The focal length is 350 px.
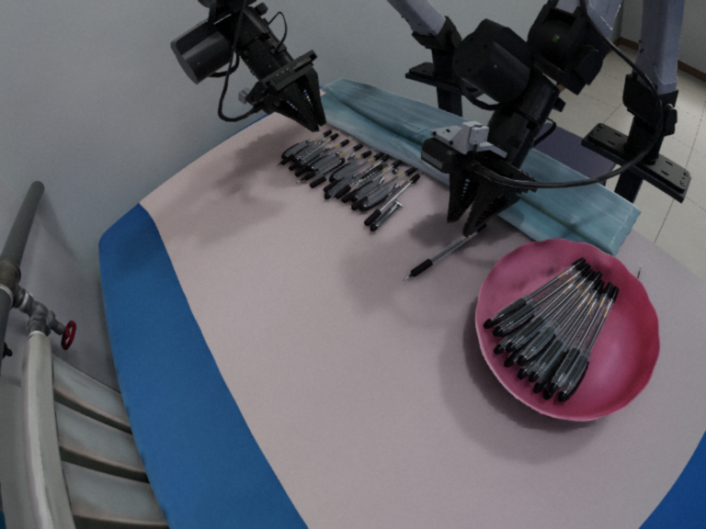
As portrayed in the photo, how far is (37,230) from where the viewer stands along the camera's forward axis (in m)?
0.551

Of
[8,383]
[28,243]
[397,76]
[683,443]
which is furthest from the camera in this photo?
[397,76]

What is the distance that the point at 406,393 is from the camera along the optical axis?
33.7cm

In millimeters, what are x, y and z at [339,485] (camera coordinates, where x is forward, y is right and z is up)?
(292, -13, -215)

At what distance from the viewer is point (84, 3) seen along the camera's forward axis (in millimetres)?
402

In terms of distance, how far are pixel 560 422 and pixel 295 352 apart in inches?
11.85

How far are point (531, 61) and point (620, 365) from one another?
12.63 inches

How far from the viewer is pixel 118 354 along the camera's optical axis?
0.451 metres

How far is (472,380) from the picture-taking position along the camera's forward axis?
328mm

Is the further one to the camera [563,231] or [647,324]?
[563,231]

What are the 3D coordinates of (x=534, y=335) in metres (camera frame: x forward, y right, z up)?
(0.305, 0.178, -0.070)

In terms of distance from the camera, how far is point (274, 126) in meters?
0.758

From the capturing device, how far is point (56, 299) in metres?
0.508

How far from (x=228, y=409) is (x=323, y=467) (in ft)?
0.442

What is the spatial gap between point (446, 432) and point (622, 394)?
17.9 centimetres

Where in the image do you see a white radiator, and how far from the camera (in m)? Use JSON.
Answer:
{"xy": [40, 425], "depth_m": 0.235}

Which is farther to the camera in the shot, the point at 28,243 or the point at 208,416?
the point at 28,243

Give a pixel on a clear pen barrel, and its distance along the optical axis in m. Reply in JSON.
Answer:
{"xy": [388, 202], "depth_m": 0.497}

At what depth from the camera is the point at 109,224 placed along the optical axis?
0.711 metres
